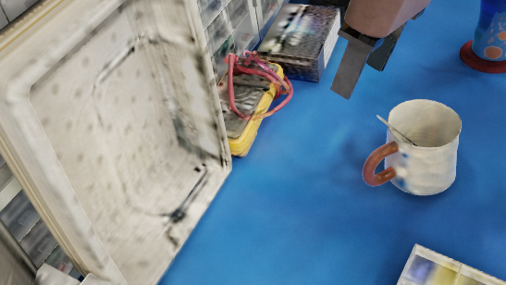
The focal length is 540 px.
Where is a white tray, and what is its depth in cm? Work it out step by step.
Position in the image: (81, 70)
Endpoints: (21, 186), (211, 65)
Apparent span = √((211 − 21)² + (186 − 65)²) = 225 px
Real span ≈ 25.1 cm
Distance = focal length × real span ÷ apparent span = 540 × 25.1 ÷ 225 = 60.2 cm
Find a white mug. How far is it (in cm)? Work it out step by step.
Position in the image: (415, 170)
Endpoints: (405, 192), (423, 99)
Apparent span = √((423 − 405)² + (192 − 99)²) = 95 px
Real span ≈ 11.7 cm
Distance = focal length × real span ÷ apparent span = 540 × 11.7 ÷ 95 = 66.5 cm
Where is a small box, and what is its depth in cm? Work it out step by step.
Position in the image: (294, 43)
Endpoints: (271, 25), (332, 51)
Apparent span = √((332 − 271)² + (51 − 25)²) = 66 px
Real span ≈ 11.0 cm
Distance = focal length × real span ÷ apparent span = 540 × 11.0 ÷ 66 = 90.0 cm
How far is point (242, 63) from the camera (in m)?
0.85
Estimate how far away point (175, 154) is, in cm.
75.8
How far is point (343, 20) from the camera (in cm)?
93.7
